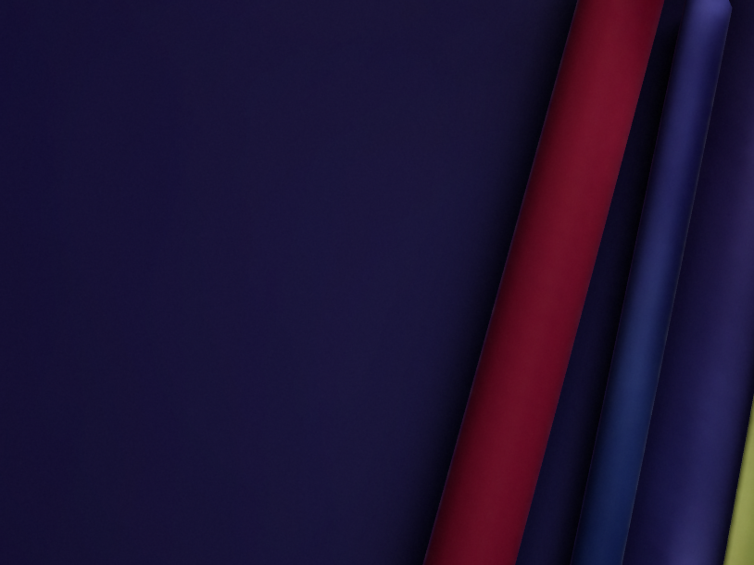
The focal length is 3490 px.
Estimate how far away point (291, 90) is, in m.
0.58
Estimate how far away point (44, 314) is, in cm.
56.9
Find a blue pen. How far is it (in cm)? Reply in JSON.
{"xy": [698, 34], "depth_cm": 57.6}
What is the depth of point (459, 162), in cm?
57.7
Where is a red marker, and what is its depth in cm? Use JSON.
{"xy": [555, 269], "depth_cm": 55.5}
